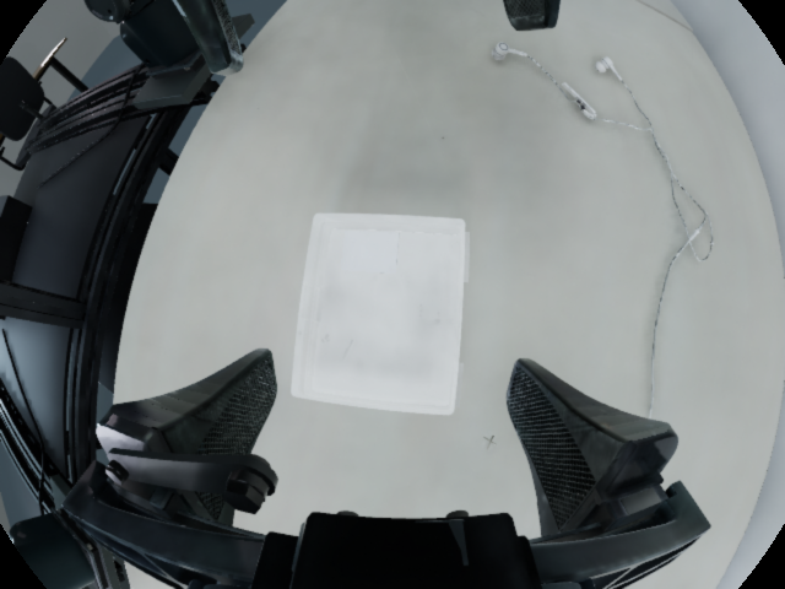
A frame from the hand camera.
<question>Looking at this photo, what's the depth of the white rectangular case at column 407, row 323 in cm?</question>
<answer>About 16 cm.</answer>
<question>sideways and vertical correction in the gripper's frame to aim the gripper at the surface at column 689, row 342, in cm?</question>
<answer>Right by 23 cm, down by 2 cm.</answer>
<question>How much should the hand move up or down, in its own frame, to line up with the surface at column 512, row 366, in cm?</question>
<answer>Down by 3 cm.</answer>
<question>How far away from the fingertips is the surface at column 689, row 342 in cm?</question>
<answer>About 24 cm.</answer>
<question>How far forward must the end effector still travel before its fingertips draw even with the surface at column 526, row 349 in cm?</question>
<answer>About 6 cm.</answer>
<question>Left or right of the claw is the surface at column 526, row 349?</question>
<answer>Right.</answer>
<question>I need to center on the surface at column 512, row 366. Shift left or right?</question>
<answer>Right.</answer>
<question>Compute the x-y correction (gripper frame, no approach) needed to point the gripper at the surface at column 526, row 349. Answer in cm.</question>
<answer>Right by 8 cm, down by 2 cm.</answer>
